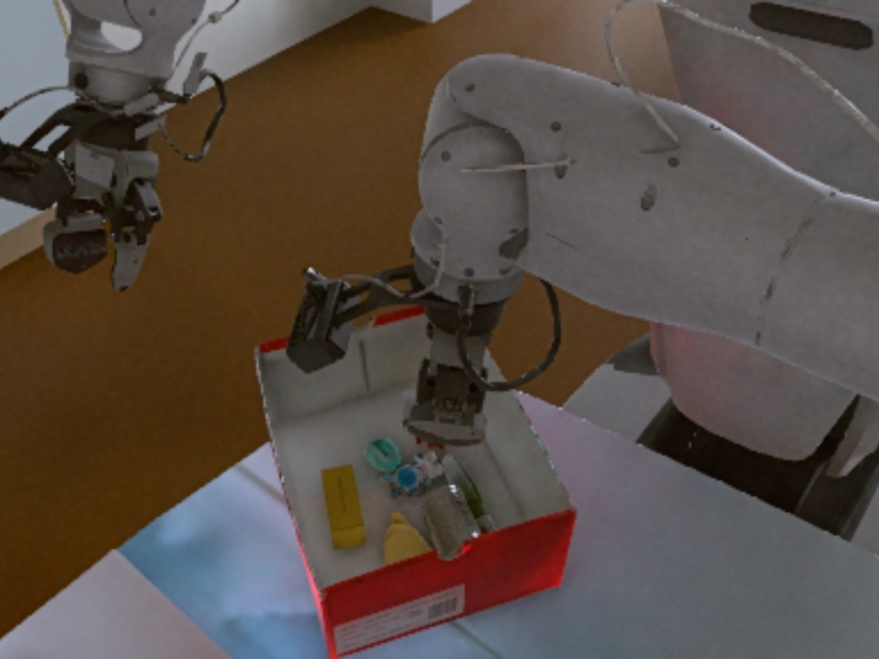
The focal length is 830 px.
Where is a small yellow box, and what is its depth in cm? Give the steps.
Pixel: (344, 506)
Edges: (337, 466), (350, 546)
Span in the image = √((350 − 337)² + (546 − 466)²) = 81 px
Real span ≈ 7.3 cm
Distance = focal length × real span / span in the image = 830 × 7.3 / 81 = 74.8 cm
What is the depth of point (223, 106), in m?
0.728
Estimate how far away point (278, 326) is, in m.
2.042
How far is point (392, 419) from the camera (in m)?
0.842
